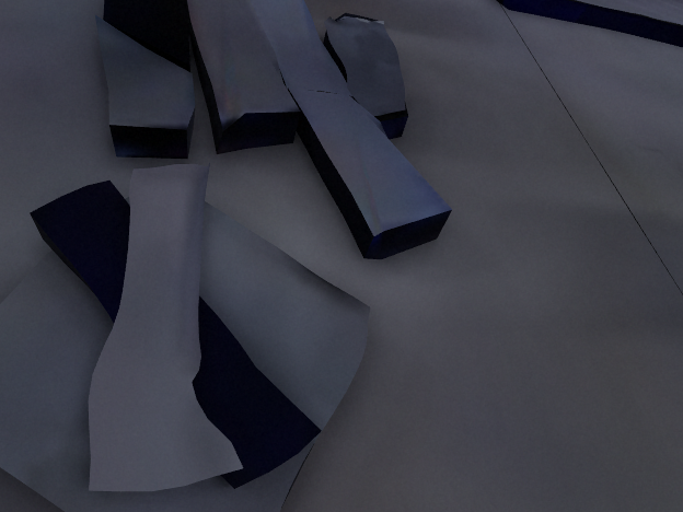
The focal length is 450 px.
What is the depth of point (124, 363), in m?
0.166
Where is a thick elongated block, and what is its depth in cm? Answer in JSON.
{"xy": [369, 188], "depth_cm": 29.0}
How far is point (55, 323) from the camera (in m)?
0.189
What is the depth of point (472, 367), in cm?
25.6
